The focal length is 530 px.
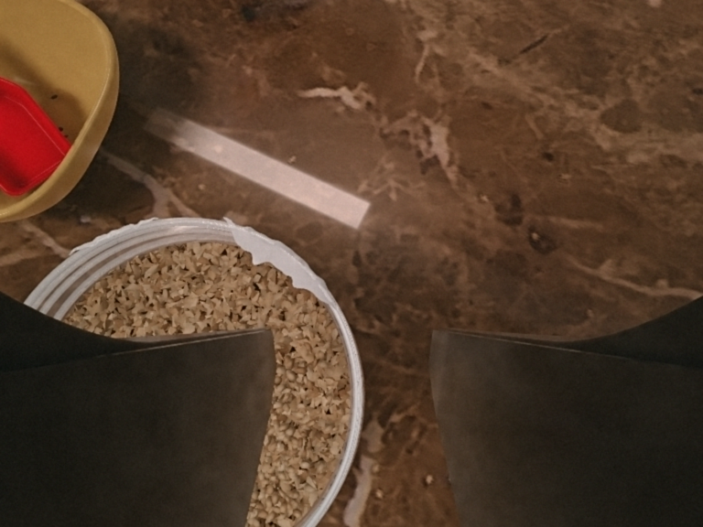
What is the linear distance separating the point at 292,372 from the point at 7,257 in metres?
0.15

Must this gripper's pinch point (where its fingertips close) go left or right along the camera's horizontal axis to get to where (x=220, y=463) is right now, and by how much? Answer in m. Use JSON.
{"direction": "left", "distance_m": 0.018}

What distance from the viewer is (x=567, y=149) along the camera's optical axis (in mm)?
226

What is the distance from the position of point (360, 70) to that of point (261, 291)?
13.4 centimetres

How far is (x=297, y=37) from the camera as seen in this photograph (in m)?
0.24

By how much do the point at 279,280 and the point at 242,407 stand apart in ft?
0.20

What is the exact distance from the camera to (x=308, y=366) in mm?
138

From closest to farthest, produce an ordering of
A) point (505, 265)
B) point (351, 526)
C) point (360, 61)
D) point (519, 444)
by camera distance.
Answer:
point (519, 444) < point (351, 526) < point (505, 265) < point (360, 61)

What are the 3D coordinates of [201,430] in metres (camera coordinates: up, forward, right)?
(-0.020, 0.065, -0.018)

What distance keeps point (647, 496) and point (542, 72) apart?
0.23 metres

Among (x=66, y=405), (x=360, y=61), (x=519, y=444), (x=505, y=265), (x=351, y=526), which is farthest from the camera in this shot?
(x=360, y=61)

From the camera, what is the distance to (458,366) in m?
0.09

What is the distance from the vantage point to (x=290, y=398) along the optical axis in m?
0.14

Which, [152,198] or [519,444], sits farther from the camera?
[152,198]

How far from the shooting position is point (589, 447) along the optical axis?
44 millimetres

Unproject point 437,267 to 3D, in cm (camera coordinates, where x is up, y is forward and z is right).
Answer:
(-0.2, 21.4, 3.4)

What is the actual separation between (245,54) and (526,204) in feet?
0.46

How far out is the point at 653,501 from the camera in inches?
1.40

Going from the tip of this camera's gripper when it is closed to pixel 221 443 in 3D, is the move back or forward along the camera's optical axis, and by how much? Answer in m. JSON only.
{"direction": "back", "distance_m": 0.042}

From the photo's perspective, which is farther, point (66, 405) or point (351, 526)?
point (351, 526)

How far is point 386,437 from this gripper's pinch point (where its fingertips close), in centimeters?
9.7

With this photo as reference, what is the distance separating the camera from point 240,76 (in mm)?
236

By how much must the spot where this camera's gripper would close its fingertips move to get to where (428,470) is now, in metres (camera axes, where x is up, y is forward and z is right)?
(-0.058, 0.081, 0.028)

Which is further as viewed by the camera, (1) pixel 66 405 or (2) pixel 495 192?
(2) pixel 495 192

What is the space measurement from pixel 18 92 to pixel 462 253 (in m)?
0.19

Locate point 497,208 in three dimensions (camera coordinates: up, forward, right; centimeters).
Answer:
(2.3, 22.0, 6.0)

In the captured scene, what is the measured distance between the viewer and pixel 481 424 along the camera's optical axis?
7.6cm
